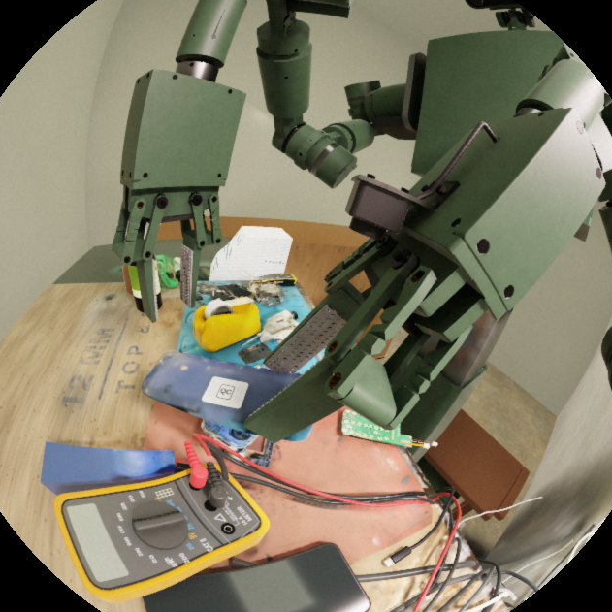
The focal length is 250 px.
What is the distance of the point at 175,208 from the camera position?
189 millimetres

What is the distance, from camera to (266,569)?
0.115 m

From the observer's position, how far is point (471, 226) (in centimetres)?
6.5

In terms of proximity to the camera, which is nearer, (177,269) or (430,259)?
(430,259)

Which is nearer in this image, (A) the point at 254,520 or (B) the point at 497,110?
(A) the point at 254,520

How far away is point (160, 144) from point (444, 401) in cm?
49.8

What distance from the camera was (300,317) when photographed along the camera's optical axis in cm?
48.3

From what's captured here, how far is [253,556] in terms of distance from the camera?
0.428 ft

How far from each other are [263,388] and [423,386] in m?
0.113

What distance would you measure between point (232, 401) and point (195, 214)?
163 millimetres

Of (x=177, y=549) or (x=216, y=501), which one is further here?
(x=216, y=501)

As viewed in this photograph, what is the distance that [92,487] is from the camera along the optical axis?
4.36 inches

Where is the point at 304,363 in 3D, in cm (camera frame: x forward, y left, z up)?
(18.0, 0.1, -4.1)

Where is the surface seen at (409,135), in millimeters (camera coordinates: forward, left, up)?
(440, -229, 375)

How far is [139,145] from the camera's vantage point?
0.416 ft

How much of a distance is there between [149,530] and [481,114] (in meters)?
0.552

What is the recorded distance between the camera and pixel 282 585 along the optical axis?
10.5cm
